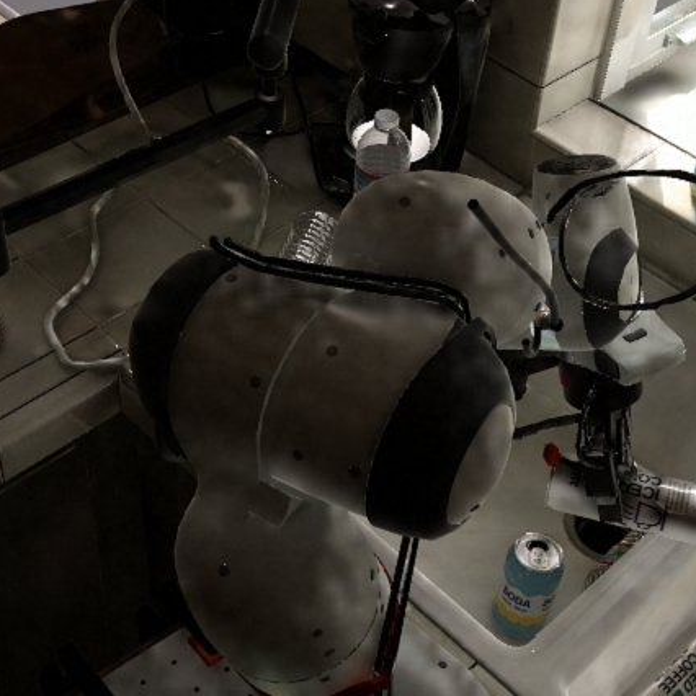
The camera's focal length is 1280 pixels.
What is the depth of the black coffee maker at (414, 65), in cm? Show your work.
Real size ~ 15.6 cm
Edges: (359, 65), (483, 65)
Size in the image = 483 - 359 = 124 px
Distance = focal length * real size / size in the image = 1280 * 15.6 / 124 = 161.0 cm
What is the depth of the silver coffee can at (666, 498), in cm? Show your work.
Real size ~ 5.7 cm
Edges: (658, 535), (672, 477)
Size in the image = sqrt((672 - 658)**2 + (535 - 477)**2) = 60 px
Distance = focal length * real size / size in the image = 1280 * 5.7 / 60 = 121.6 cm
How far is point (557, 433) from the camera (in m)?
1.714
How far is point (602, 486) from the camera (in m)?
1.155
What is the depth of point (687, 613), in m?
1.383
